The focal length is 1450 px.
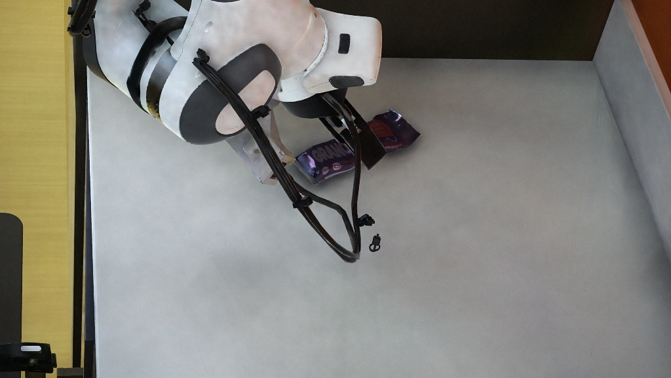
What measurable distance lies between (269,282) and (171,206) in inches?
5.41

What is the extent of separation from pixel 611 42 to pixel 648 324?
1.230ft

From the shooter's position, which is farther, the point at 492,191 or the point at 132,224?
the point at 492,191

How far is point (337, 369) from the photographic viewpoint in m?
1.382

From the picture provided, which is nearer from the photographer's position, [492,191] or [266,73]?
[266,73]

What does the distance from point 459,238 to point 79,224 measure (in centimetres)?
55.6

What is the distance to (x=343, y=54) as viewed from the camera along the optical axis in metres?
1.359

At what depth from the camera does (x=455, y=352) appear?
1.415 metres

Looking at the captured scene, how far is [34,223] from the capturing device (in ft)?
8.492

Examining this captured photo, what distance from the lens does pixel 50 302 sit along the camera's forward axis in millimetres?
2474

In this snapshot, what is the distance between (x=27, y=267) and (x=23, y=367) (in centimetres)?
119.9

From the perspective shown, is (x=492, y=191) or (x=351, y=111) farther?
(x=492, y=191)

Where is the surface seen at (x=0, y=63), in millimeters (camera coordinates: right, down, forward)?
(-657, -245, 2855)

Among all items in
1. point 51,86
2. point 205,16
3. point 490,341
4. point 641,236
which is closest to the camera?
point 205,16

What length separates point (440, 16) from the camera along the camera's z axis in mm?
1663

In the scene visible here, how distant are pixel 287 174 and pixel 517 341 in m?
0.362

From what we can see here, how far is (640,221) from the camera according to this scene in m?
1.573

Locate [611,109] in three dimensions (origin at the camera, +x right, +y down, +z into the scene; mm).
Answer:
(321, -92, 1689)

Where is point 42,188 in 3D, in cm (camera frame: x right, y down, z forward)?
(-53.3, -0.2, 264.9)

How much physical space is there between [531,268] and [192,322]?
35.9 centimetres

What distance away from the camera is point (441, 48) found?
1.700 m

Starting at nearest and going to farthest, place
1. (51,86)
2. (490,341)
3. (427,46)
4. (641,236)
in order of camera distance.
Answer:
(490,341) < (641,236) < (427,46) < (51,86)

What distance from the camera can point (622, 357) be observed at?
1440 mm
